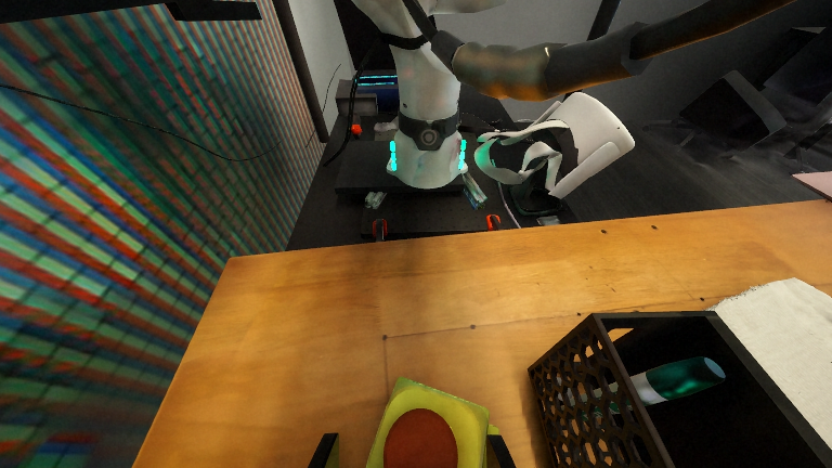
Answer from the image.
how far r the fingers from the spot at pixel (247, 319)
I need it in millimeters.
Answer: 264
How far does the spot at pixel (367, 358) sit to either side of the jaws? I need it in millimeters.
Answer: 50 to the left
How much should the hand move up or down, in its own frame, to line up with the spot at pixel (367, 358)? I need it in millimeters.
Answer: 20 down
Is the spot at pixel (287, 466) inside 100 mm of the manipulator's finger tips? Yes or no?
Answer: No
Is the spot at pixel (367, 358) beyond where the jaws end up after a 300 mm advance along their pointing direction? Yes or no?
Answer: No
